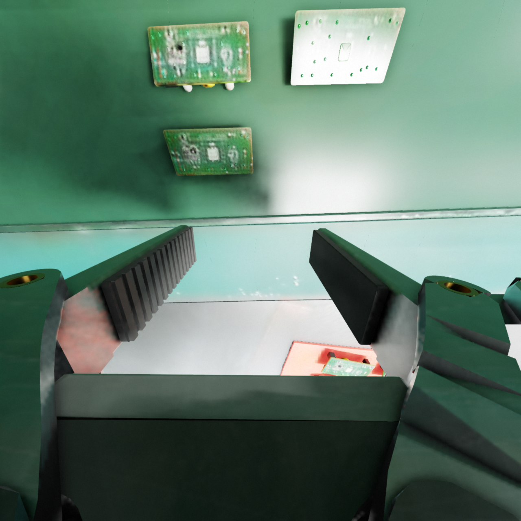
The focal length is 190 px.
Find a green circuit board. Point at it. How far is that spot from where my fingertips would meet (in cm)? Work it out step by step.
Where the fingertips would meet: pixel (253, 240), depth ≈ 11.7 cm
Green circuit board: pixel (221, 42), depth ≈ 10.6 cm
Forward = object depth - fingertip depth = 10.6 - 11.7 = -1.1 cm
Right of the fingertips ≈ -1.8 cm
Down from the fingertips ≈ -11.0 cm
Straight-line distance = √(forward² + right² + down²) = √((-1.1)² + (-1.8)² + (-11.0)²) = 11.2 cm
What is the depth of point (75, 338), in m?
0.041
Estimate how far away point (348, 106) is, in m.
0.130
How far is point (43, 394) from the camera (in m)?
0.018
